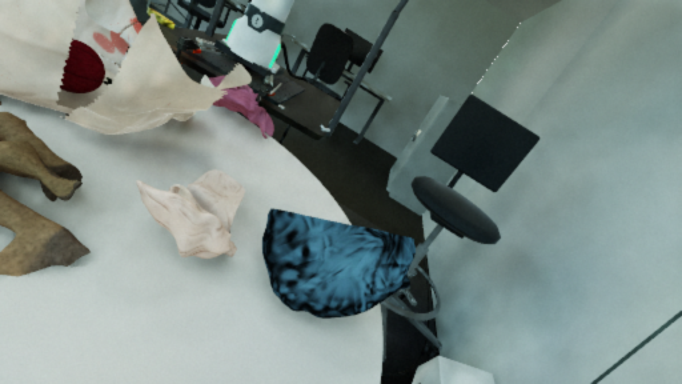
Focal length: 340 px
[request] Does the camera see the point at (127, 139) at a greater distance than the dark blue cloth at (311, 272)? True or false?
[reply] True
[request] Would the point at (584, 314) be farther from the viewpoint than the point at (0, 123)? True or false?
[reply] True
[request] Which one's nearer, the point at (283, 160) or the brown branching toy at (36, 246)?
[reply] It's the brown branching toy at (36, 246).
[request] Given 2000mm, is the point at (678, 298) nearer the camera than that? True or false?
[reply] True
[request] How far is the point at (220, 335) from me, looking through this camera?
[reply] Approximately 314mm.
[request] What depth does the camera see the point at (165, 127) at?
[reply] Estimated at 594mm.
